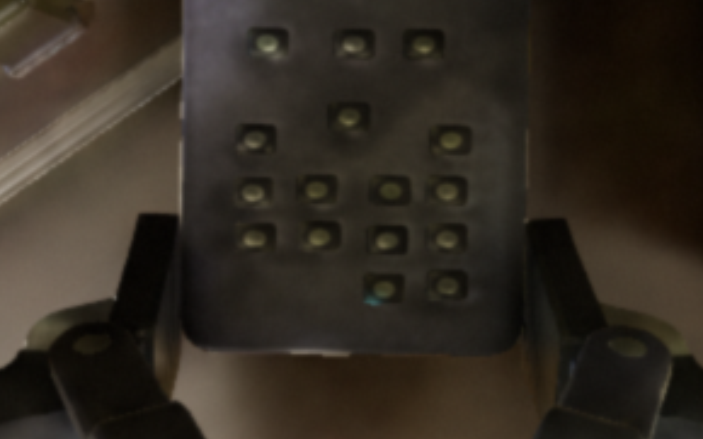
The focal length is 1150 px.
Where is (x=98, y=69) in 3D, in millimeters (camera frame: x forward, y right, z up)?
(241, -53, 32)

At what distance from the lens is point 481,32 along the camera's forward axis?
7.44 inches

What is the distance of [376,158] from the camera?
19.0 centimetres

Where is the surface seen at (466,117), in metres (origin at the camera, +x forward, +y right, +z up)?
(0.190, 0.019, 0.017)

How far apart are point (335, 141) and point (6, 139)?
8.7 cm

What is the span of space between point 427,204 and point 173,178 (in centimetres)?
7.7

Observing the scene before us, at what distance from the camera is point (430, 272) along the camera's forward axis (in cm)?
19.2

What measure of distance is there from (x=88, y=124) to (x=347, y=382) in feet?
0.258

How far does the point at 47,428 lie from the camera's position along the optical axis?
156 millimetres

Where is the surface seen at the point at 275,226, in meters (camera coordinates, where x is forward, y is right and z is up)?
(0.191, -0.013, -0.001)

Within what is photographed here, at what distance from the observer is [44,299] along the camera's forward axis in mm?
250

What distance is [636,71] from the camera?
0.816ft

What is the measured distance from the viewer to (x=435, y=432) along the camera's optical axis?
0.834ft

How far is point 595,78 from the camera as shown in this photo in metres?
0.249

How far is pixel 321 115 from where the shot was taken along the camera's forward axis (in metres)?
0.189
